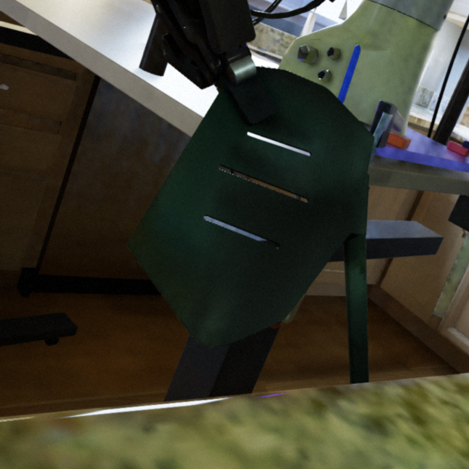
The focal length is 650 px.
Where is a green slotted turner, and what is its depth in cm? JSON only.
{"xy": [200, 262], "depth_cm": 39.0}
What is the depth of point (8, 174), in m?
1.767
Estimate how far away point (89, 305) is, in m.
2.102
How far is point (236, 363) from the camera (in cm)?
78.9
